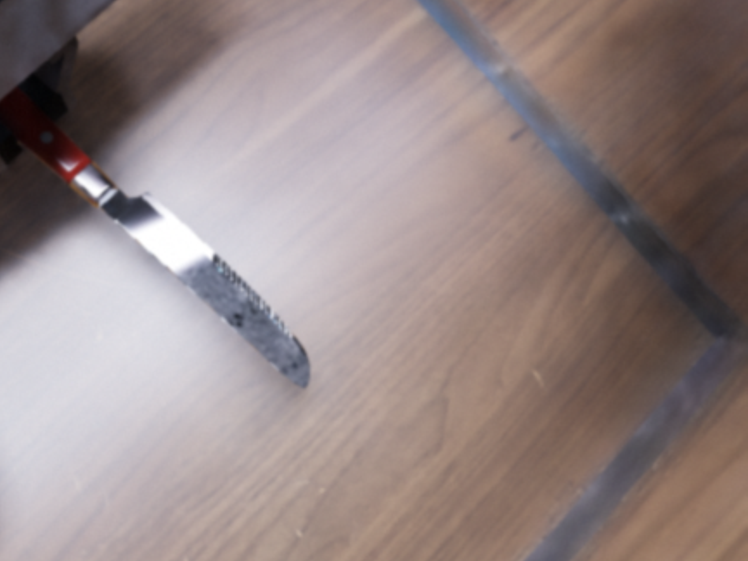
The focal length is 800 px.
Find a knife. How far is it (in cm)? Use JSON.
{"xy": [37, 123], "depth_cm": 32.2}
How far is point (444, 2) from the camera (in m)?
0.424
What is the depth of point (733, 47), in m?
0.452
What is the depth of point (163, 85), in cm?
39.0
